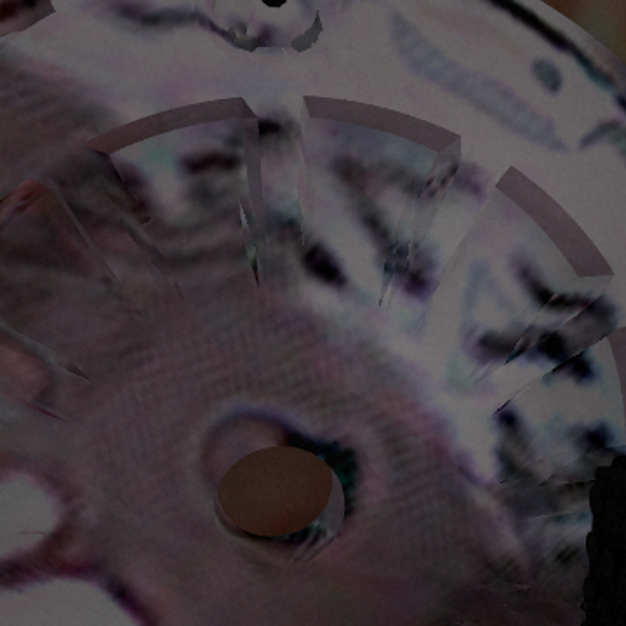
How far would my fingertips travel in a straight line to get to the spot at (399, 32)? In centimeters, please.
5.9 cm.

How far would my fingertips travel in a straight line to get to the spot at (524, 343)? In centimeters, please.
4.0 cm.

